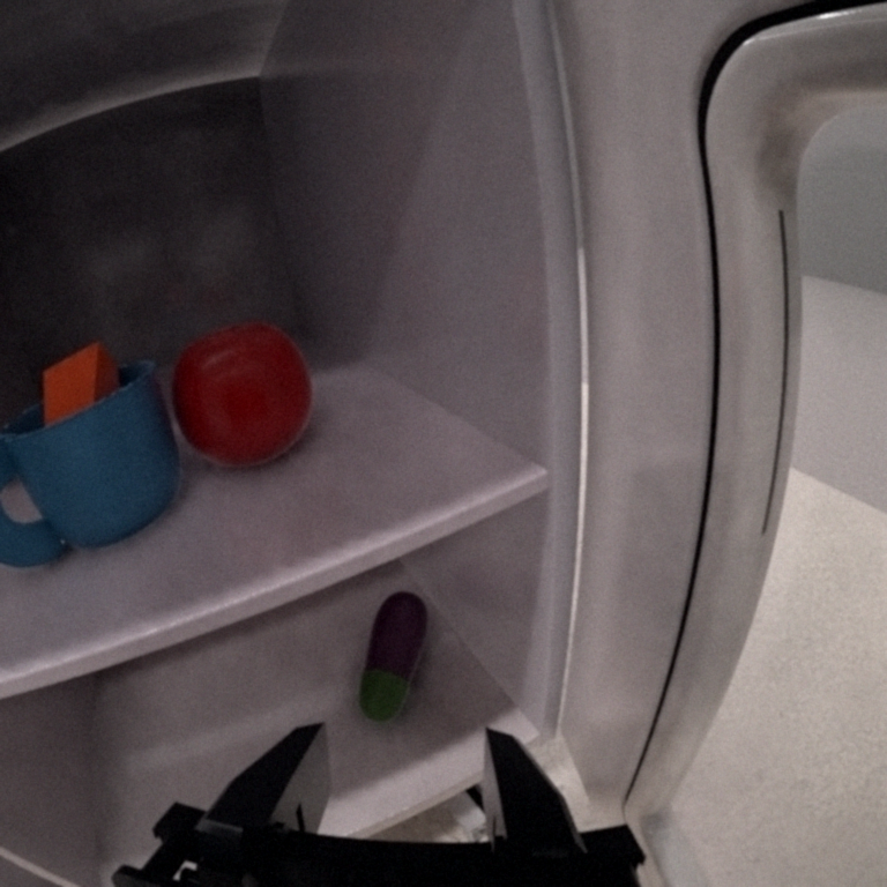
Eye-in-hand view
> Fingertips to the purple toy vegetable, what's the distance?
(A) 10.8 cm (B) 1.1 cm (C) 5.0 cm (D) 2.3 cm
A
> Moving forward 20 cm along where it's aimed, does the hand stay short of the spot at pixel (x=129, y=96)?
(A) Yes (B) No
B
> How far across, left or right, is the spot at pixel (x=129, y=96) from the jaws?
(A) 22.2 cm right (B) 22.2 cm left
B
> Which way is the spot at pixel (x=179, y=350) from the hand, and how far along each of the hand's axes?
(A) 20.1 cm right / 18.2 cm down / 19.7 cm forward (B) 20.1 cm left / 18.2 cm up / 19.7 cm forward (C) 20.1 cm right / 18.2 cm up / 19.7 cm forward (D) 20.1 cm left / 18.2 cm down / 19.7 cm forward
B
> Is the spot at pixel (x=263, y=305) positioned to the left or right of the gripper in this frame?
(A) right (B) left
B
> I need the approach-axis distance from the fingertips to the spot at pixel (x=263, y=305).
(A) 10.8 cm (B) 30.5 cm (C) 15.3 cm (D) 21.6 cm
D
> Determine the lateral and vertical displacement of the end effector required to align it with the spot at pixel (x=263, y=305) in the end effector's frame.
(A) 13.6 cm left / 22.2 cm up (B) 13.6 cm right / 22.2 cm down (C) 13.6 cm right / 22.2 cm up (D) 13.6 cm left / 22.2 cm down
A
